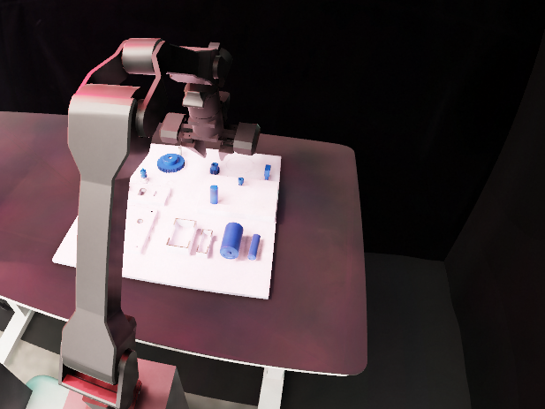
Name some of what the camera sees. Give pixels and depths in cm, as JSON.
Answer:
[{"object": "large blue cylinder", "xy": [230, 238], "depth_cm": 61.1}]

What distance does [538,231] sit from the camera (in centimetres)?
96.4

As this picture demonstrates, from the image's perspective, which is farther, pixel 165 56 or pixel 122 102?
pixel 165 56

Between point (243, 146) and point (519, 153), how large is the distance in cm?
102.5

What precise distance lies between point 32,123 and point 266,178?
71.9 centimetres

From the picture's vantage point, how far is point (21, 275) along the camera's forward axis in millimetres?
538

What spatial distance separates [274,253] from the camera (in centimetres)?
64.6

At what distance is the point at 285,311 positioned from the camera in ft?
1.842

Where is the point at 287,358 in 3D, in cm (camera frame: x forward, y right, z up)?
(50.3, 2.5, -22.1)

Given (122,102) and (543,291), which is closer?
(122,102)

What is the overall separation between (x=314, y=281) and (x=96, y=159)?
417mm

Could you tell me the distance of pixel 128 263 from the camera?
586 mm

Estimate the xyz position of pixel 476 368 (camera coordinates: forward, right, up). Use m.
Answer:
(1.159, 0.779, -0.616)

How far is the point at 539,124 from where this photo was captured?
0.973 meters

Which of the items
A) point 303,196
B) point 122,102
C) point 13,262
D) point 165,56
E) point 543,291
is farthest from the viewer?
point 543,291

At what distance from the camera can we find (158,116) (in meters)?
0.331

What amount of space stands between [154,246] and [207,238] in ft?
0.312

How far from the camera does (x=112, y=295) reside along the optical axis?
342mm
